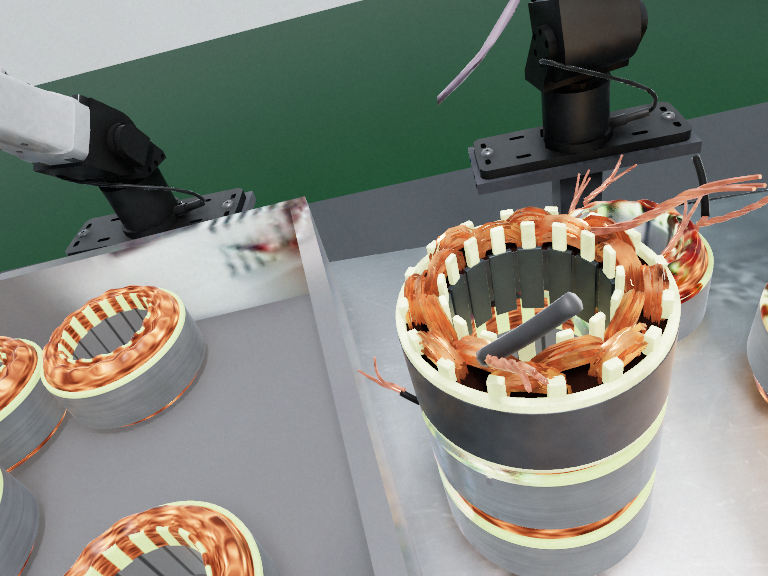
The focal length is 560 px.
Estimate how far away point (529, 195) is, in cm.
178.1
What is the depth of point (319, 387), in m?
0.411
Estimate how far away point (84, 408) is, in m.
0.400
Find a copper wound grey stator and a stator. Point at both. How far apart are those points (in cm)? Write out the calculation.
Copper wound grey stator: pixel (529, 418), depth ≈ 19.6 cm
Stator: pixel (89, 371), depth ≈ 38.9 cm
Offset in the image plane ≈ 25.5 cm
Depth offset = 38.9 - 19.6 = 19.3 cm
Straight-line distance = sqrt(offset in the image plane^2 + depth offset^2) = sqrt(25.5^2 + 19.3^2) = 32.0 cm
